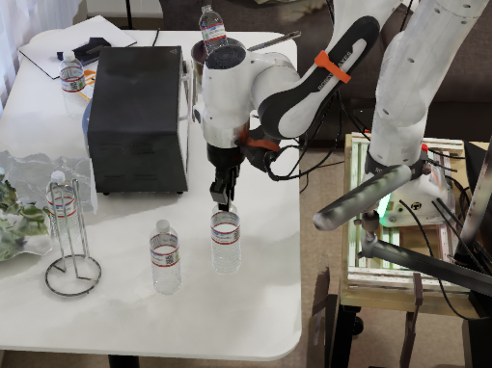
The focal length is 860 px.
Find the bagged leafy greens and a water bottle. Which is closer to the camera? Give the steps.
Bagged leafy greens: pixel (2, 212), depth ≈ 194.1 cm
Water bottle: pixel (165, 250), depth ≈ 176.4 cm
Depths: 176.4 < 194.1
Closer: water bottle
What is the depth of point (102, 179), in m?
2.042
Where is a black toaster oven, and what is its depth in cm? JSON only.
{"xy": [122, 131], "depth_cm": 194.9}
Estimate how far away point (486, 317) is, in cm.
168.3
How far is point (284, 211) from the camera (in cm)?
204.9
